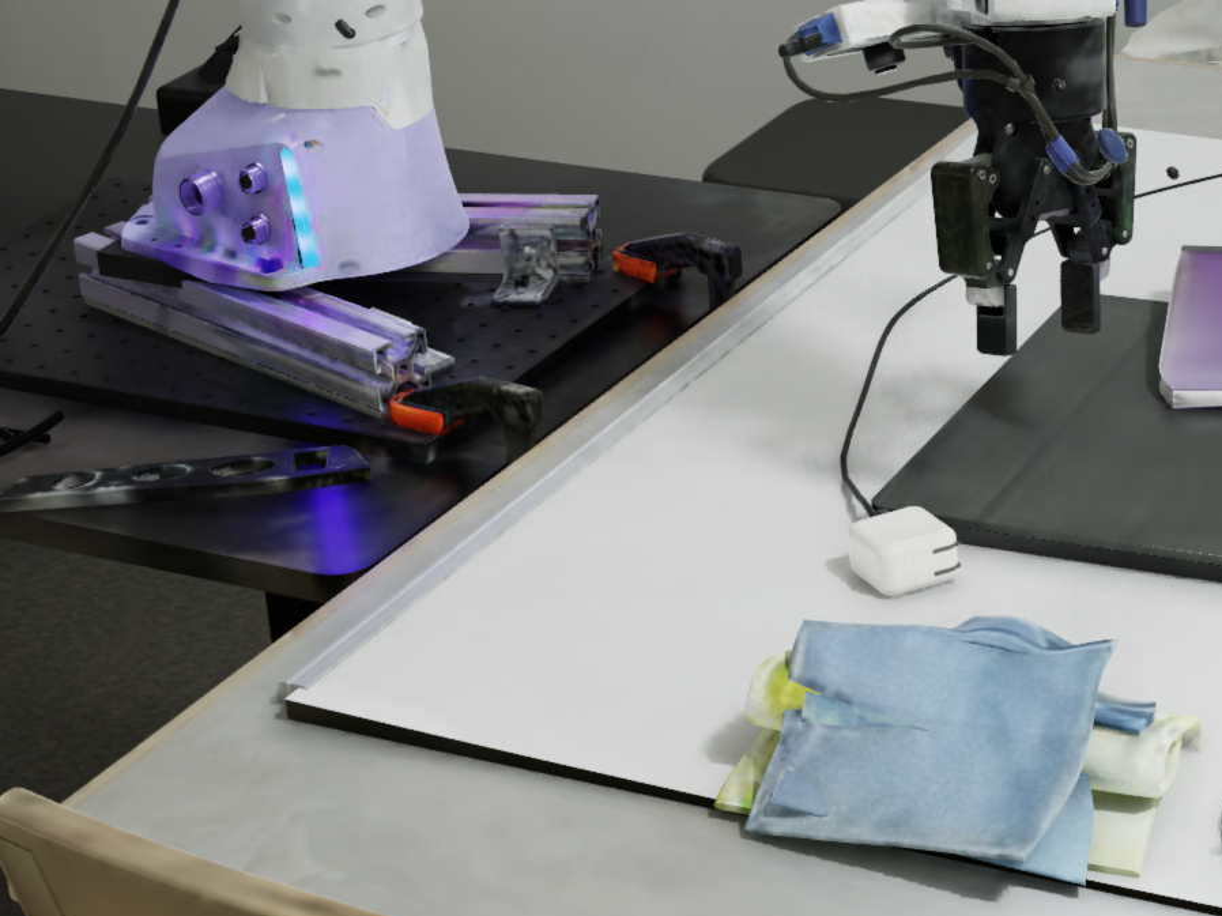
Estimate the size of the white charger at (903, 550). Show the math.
Physical size ≈ 5.9 cm
Endpoints: (850, 565), (956, 536)
Apparent size = sqrt((956 - 850)^2 + (565 - 536)^2) = 110 px
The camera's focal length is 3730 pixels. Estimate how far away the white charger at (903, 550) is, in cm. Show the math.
Distance from the camera = focal length * physical size / apparent size = 3730 * 5.9 / 110 = 200.1 cm
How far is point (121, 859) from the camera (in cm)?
146.4
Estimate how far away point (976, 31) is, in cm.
191.2
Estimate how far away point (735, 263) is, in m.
2.32
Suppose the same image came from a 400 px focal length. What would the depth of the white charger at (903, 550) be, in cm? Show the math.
Distance from the camera = focal length * physical size / apparent size = 400 * 5.9 / 110 = 21.5 cm
